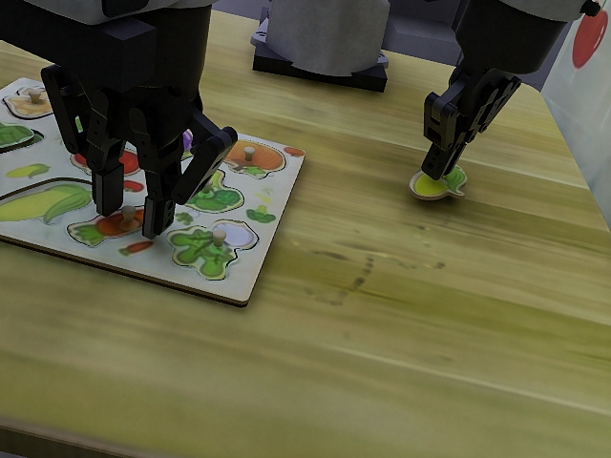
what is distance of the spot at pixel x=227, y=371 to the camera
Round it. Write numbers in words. Fourteen inches.
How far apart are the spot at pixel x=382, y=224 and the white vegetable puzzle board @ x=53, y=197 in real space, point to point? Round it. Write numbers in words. Eleven inches.
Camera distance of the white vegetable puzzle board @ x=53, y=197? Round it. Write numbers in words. Seventeen inches.
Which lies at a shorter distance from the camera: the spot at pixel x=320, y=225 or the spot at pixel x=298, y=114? The spot at pixel x=320, y=225.
